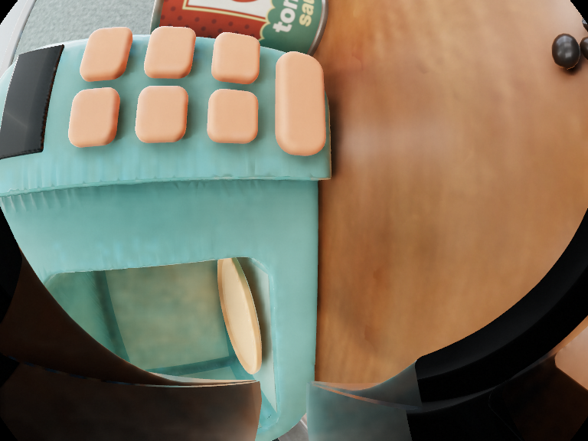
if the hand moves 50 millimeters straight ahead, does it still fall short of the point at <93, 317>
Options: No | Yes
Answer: No
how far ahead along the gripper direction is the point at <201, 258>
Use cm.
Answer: 2.0 centimeters.
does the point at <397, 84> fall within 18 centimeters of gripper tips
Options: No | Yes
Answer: Yes
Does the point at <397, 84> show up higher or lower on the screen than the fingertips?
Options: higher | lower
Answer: higher
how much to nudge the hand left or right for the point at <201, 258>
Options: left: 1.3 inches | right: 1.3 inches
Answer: left: 1.3 inches
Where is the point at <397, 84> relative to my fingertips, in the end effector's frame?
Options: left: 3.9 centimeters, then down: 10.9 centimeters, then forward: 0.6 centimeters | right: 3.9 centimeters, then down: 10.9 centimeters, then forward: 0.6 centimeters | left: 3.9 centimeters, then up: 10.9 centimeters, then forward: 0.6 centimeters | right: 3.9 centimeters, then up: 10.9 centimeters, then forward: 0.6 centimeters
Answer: right: 3.9 centimeters, then up: 10.9 centimeters, then forward: 0.6 centimeters
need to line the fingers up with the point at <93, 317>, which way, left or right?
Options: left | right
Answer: left
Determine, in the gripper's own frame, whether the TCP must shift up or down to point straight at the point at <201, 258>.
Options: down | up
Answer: up
